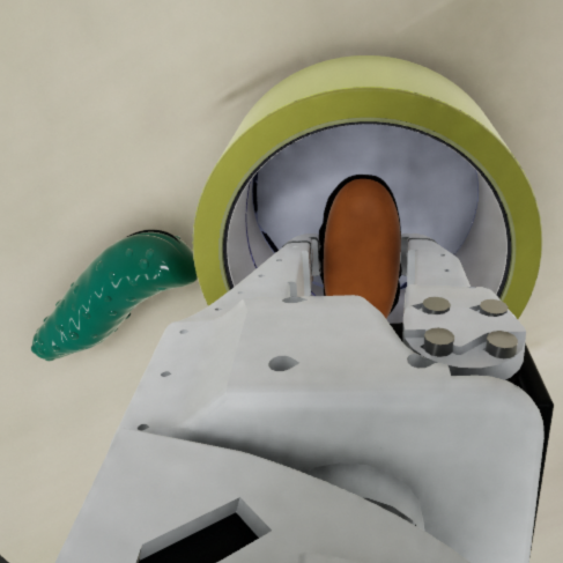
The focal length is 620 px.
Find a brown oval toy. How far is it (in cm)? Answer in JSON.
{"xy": [367, 220], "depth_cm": 16.4}
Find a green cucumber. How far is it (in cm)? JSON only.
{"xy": [106, 295], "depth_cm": 20.4}
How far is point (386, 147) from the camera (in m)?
0.206
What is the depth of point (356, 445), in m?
0.089
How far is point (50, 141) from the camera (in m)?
0.210
